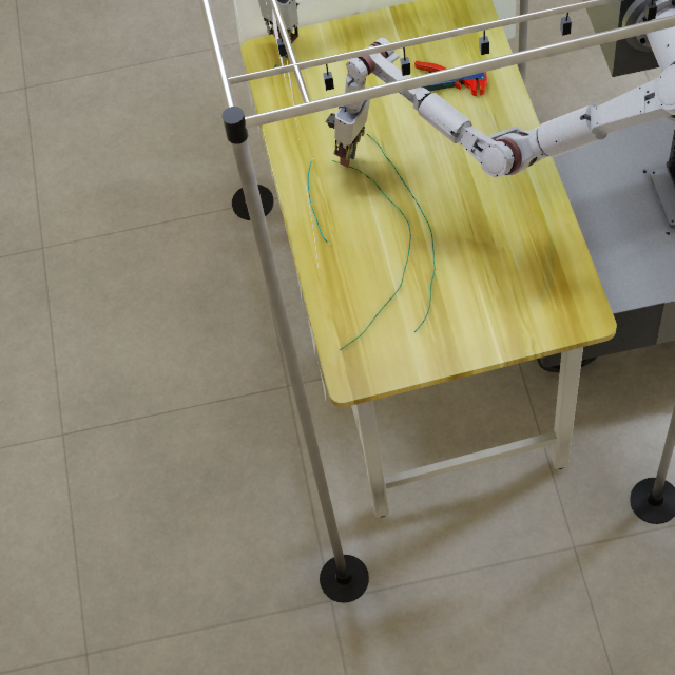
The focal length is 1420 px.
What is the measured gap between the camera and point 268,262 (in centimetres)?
219.2

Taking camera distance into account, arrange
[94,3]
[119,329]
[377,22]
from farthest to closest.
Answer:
[94,3]
[119,329]
[377,22]

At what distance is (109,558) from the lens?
351.4 centimetres

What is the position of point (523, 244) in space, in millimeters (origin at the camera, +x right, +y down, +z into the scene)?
(392, -197, 2987)

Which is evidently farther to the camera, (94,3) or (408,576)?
(94,3)

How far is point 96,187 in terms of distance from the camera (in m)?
4.091

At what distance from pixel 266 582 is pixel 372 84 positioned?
3.994ft

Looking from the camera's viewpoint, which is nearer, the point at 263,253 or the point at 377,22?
the point at 263,253

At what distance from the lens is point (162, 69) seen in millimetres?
4292

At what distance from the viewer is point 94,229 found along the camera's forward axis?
4.017m

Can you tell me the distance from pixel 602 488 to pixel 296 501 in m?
0.757

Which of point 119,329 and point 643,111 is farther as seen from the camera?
point 119,329

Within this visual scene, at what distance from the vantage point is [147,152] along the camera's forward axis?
4.138 meters

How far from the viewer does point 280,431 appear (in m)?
3.646

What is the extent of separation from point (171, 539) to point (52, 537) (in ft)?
0.998

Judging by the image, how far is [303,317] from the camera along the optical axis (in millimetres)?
3810

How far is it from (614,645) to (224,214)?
1.600 meters

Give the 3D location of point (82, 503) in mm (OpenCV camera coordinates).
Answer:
(-646, 421, 3595)

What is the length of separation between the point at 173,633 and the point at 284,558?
0.320 metres

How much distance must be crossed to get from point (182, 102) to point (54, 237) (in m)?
0.576

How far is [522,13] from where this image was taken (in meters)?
3.582

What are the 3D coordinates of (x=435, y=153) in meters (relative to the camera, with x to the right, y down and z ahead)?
(0.215, -0.405, 3.125)

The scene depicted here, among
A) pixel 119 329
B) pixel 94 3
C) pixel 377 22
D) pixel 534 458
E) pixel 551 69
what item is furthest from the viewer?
pixel 94 3
